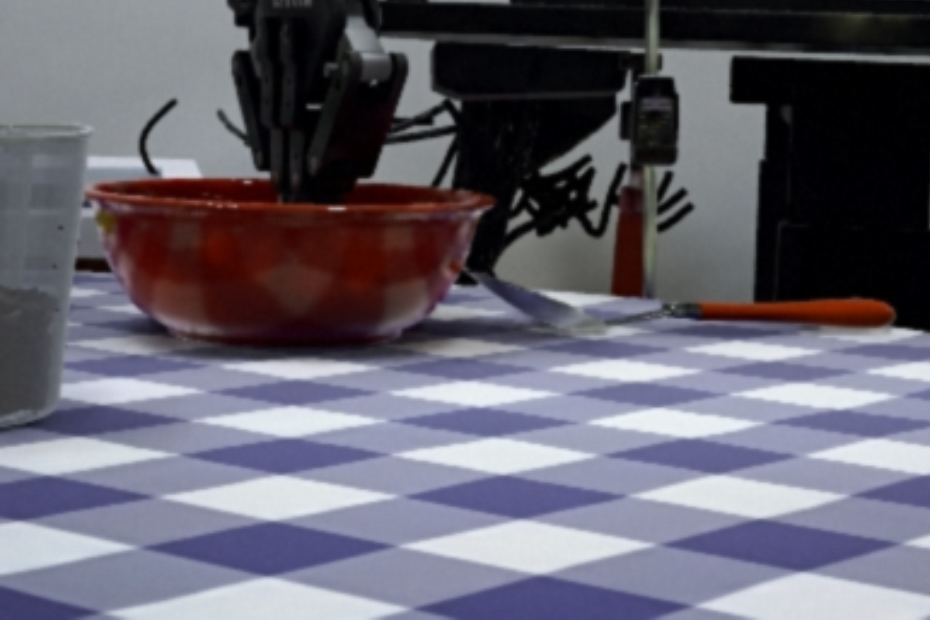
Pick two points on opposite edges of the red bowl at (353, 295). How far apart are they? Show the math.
Actual size ≈ 13.4 cm
Opposite edges: (109, 262), (463, 262)
Size in pixels = 463 − 109 = 354 px
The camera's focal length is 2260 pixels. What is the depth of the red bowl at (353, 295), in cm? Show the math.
Depth = focal length × actual size ÷ size in pixels = 2260 × 13.4 ÷ 354 = 85.5 cm
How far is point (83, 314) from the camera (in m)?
0.94
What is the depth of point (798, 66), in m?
1.18
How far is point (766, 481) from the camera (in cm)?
61.8
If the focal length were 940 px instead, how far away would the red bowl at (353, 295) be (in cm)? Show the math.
Depth = focal length × actual size ÷ size in pixels = 940 × 13.4 ÷ 354 = 35.6 cm
